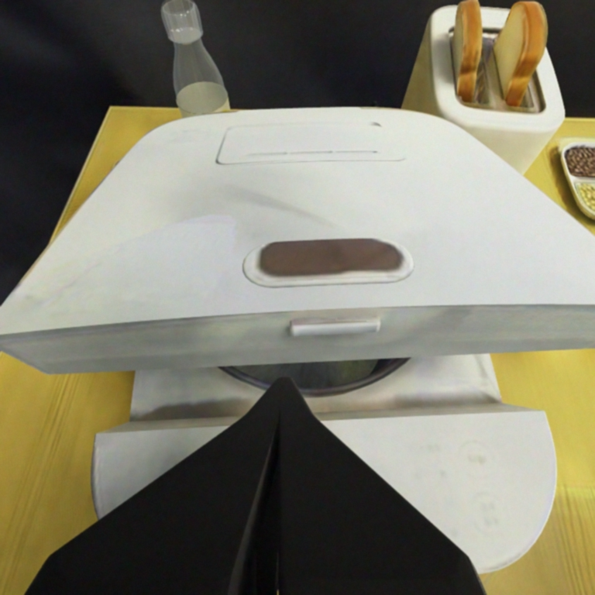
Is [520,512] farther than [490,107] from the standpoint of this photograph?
No

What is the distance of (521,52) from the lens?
0.307m

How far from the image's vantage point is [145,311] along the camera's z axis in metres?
0.107

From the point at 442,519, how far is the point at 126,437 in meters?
0.152

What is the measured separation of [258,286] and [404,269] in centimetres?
5.0

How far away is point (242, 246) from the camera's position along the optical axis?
0.127 m

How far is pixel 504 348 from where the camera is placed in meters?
0.137

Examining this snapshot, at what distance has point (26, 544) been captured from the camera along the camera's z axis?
0.299 metres

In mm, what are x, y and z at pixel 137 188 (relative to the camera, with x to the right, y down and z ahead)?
(-82, -56, 171)

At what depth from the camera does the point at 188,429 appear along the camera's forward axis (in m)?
0.163

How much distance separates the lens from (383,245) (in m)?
0.124

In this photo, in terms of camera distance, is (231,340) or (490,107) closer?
(231,340)

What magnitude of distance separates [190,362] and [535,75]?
0.439m

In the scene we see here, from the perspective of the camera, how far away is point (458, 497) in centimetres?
15.2

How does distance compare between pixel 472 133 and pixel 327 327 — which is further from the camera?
pixel 472 133

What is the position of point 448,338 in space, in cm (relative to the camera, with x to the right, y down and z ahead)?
(5.7, 1.5, 12.6)

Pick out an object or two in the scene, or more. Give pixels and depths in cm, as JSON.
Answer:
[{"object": "white divided dish", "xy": [572, 182], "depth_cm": 47.3}, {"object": "clear bottle", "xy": [197, 88], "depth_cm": 39.8}, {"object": "bread slice", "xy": [521, 37], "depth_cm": 30.8}]

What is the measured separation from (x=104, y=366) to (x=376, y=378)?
0.487ft
